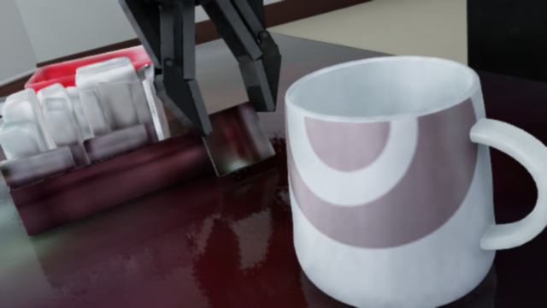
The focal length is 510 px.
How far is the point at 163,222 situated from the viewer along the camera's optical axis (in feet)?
1.08

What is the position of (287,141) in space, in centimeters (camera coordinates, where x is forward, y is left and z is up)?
(23.0, -0.6, 0.6)

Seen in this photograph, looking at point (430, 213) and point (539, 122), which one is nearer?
point (430, 213)

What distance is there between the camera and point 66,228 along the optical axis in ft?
1.13

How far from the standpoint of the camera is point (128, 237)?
12.60 inches

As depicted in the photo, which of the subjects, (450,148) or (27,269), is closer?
(450,148)

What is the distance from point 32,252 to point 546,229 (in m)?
0.30

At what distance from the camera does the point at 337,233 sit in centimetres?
21.4

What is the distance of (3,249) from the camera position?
33.3 centimetres

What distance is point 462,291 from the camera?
0.22 meters

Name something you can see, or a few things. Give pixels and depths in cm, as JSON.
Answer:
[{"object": "maroon tray", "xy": [70, 192], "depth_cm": 34.3}, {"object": "small rectangular block", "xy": [242, 148], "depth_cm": 36.9}, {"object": "white mug", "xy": [382, 196], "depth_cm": 19.8}]

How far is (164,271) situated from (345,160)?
0.14m

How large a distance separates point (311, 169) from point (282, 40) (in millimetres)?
590

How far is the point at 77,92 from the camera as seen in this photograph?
0.38 m

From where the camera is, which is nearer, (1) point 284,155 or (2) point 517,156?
(2) point 517,156

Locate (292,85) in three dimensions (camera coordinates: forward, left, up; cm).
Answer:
(24.1, -0.9, 3.2)

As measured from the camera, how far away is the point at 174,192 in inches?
14.46

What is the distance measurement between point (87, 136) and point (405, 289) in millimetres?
274
